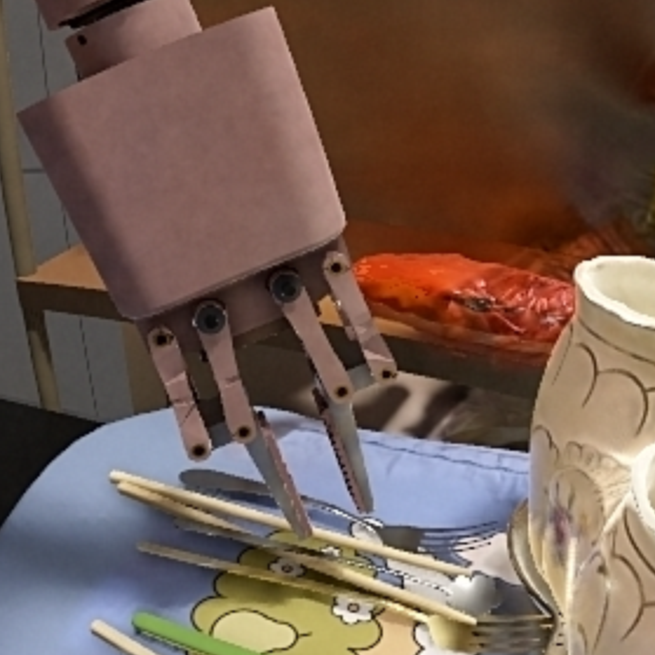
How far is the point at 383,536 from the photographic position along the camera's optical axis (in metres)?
0.361

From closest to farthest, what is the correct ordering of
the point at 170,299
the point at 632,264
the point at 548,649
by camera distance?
the point at 170,299, the point at 548,649, the point at 632,264

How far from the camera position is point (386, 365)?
26.3 centimetres

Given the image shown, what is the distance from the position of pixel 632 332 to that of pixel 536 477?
8.9 centimetres

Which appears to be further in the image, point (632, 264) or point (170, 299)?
point (632, 264)

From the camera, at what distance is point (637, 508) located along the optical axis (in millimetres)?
205

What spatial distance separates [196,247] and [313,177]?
0.044 metres

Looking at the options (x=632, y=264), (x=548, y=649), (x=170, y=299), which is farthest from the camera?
(x=632, y=264)

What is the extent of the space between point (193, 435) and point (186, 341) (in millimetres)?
36

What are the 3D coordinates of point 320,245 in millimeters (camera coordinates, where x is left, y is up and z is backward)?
(2, 28, -236)

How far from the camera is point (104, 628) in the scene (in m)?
0.286

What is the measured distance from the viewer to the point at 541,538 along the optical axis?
1.008 ft

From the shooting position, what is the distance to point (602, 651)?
20.7 cm

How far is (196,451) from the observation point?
0.258 meters

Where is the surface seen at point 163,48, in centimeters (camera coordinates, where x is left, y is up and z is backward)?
(4.6, 8.6, -19.7)

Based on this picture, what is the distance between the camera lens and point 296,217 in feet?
0.750

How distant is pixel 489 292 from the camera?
0.665m

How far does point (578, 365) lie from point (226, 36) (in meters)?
0.178

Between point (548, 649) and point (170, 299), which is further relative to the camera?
point (548, 649)

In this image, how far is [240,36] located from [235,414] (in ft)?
0.436

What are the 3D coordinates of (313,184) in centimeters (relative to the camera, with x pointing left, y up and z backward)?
(0.4, 4.7, -22.8)

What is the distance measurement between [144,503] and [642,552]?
0.899 feet

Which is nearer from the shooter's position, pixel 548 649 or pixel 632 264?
pixel 548 649
